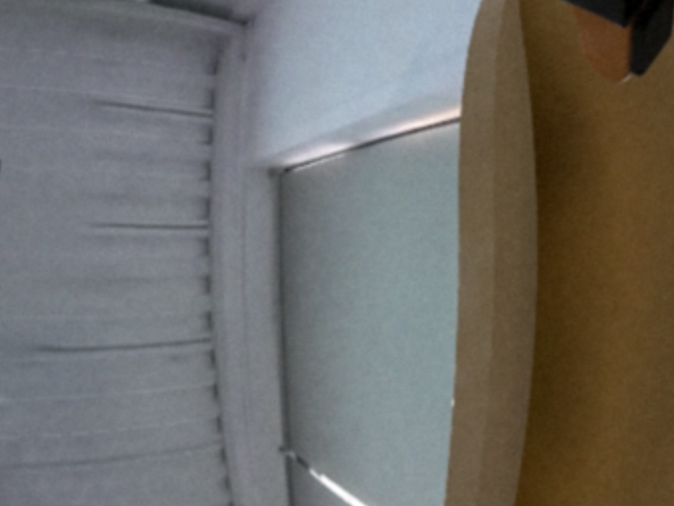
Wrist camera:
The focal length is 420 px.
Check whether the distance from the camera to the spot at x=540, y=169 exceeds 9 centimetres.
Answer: Yes.
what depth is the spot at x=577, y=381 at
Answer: 12.9 centimetres.
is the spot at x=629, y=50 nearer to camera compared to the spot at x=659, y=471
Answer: Yes.
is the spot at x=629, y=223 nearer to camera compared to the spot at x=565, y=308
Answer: Yes.
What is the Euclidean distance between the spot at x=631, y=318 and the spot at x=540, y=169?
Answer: 6.5 centimetres.
